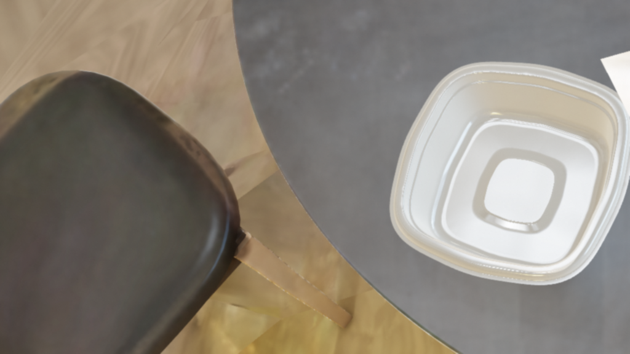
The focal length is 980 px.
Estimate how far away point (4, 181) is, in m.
1.37
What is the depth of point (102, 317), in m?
1.22
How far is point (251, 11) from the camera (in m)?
0.97
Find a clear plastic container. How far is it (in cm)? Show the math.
Location: (486, 158)
Opposite edges: (403, 144), (623, 199)
Apparent size = √((623 - 403)² + (199 - 144)²) = 227 px
Real size ≈ 17.7 cm
Depth = focal length · real size / apparent size = 980 · 17.7 / 227 = 76.4 cm
